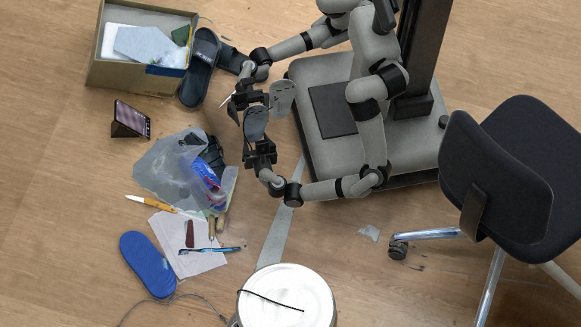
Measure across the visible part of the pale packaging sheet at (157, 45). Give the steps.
Physical size: about 28.1 cm
Edge pixels: (103, 42), (189, 48)
Apparent size = sqrt((189 - 103)^2 + (48 - 42)^2) = 86 px
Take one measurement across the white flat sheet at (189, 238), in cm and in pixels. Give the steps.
Physical size: about 16.1 cm
Edge pixels: (164, 251), (208, 229)
Apparent size = sqrt((208 - 164)^2 + (251 - 229)^2) = 49 px
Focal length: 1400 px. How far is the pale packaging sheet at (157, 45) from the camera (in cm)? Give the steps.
Distance from the camera = focal length * physical size / apparent size = 1400 * 28.1 / 86 = 457.4 cm
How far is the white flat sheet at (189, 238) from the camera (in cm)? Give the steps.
Distance from the camera = focal length * physical size / apparent size = 1400 * 16.1 / 49 = 460.0 cm
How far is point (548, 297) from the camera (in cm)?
442.9
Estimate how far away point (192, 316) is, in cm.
432.1
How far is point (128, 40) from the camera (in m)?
4.574
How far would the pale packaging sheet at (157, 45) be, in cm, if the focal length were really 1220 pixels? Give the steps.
Distance from the camera = focal length * physical size / apparent size = 1220 * 28.1 / 86 = 398.6 cm
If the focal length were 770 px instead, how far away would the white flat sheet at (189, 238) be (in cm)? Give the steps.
Distance from the camera = focal length * physical size / apparent size = 770 * 16.1 / 49 = 253.0 cm
